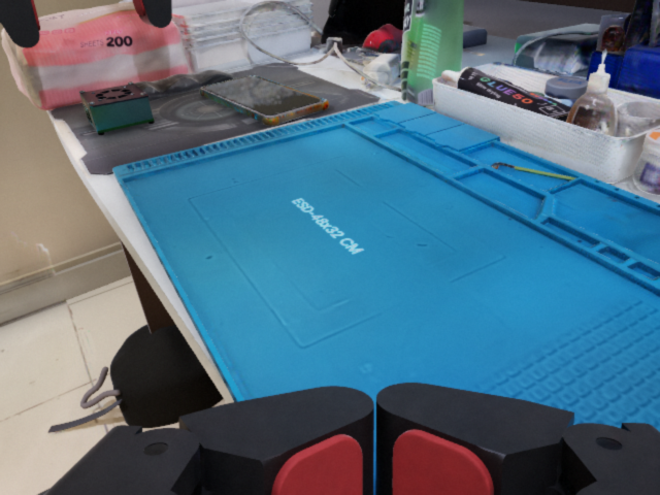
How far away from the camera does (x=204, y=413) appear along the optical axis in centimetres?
15.1

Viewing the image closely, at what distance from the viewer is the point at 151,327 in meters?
1.281

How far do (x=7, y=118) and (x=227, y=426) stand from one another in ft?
5.215

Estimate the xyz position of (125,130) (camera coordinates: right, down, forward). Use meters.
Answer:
(-0.222, -0.127, 0.556)

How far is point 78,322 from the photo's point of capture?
1.612 meters

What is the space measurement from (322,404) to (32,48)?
62.8 centimetres

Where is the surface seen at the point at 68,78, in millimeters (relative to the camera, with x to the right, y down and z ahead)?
(-321, -207, 630)

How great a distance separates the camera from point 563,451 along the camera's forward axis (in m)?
0.132

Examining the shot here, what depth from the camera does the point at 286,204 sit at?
392 mm

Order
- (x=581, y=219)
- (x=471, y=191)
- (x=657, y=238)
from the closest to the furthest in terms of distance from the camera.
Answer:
(x=657, y=238) → (x=581, y=219) → (x=471, y=191)

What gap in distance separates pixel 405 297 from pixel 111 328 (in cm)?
148.9

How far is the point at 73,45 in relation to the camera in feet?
2.045

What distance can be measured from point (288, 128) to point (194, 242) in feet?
0.704

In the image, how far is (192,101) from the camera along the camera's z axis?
63.2 centimetres

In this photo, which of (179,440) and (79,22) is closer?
(179,440)

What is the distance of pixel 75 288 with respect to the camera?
67.29 inches

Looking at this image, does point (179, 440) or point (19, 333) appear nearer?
point (179, 440)
